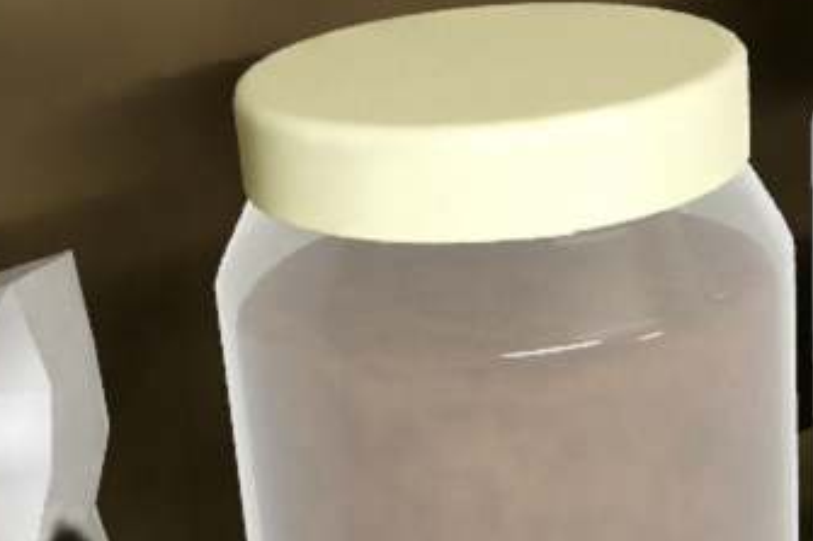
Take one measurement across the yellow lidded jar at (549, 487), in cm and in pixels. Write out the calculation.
True span ≈ 7.3 cm
Endpoints: (240, 492), (798, 484)
Span in the image = √((798 - 240)² + (492 - 484)²) = 558 px
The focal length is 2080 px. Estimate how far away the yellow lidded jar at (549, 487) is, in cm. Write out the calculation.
Distance = focal length · true span / span in the image = 2080 · 7.3 / 558 = 27.2 cm
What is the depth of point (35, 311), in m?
0.228
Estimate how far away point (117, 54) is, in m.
0.361
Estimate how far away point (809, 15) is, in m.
0.453
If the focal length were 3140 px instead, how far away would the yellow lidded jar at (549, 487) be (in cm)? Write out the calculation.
Distance = focal length · true span / span in the image = 3140 · 7.3 / 558 = 41.1 cm
